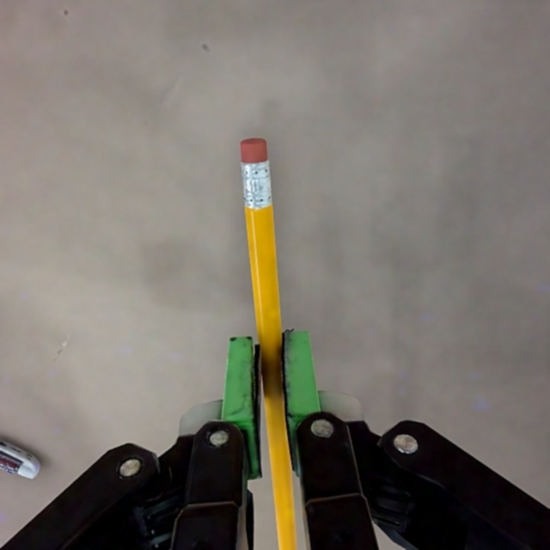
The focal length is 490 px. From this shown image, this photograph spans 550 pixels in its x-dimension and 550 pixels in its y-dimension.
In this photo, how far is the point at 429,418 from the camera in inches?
8.47

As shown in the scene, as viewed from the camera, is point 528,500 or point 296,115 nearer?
point 528,500

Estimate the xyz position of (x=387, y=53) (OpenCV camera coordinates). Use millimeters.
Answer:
(33, -65, 145)

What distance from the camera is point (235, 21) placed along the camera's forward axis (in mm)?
146

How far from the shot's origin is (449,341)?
19.3cm

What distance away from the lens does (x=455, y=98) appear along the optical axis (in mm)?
148

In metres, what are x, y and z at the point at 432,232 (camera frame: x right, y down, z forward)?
(0.055, -0.015, 0.171)

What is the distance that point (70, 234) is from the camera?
0.192 metres

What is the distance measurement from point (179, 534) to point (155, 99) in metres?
0.129

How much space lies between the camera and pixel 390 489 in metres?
0.105

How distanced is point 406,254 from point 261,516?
17.5 cm

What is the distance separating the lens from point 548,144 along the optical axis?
0.496ft

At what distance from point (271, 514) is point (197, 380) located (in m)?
0.099

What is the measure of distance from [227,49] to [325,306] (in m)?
0.098

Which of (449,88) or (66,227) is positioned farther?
(66,227)

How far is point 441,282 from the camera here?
18.0 centimetres

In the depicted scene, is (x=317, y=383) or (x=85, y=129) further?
(x=317, y=383)
